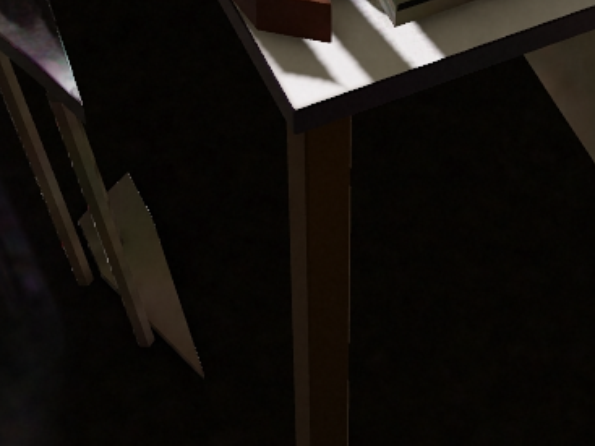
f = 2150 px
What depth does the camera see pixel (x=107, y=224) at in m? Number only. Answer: 2.49
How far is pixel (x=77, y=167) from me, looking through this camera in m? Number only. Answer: 2.39
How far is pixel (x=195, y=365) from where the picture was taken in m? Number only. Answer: 2.70
